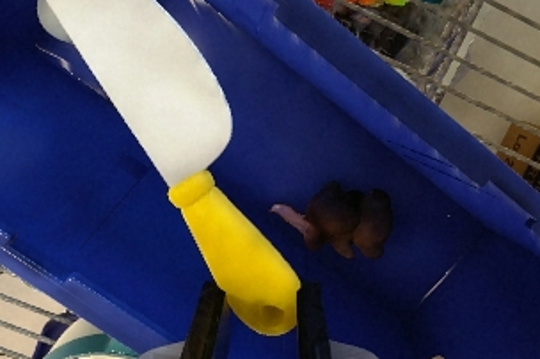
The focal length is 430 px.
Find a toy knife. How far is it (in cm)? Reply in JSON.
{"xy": [96, 2], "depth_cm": 11.4}
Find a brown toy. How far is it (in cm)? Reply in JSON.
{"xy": [317, 226], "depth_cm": 26.2}
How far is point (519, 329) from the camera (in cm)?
23.6
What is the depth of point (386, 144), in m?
0.279
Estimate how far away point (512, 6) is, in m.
0.978
